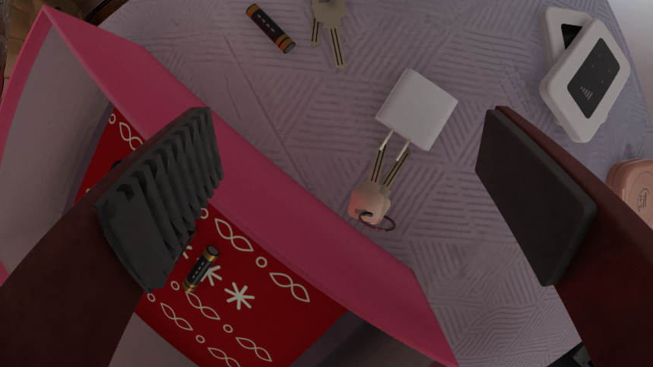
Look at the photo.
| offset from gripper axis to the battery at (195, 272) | 111 mm to the left, then 132 mm down. |
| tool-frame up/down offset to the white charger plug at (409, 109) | 31 mm down. |
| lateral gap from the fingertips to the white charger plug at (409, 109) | 36 mm to the right. |
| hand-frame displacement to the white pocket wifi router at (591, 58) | 182 mm to the right, then 12 mm up, then 119 mm forward. |
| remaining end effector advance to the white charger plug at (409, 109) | 106 mm. |
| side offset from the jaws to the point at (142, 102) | 93 mm to the left. |
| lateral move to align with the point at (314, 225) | 18 mm to the left. |
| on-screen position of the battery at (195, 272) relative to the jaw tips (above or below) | Below. |
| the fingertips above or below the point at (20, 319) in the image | Above. |
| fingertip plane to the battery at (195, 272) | 60 mm. |
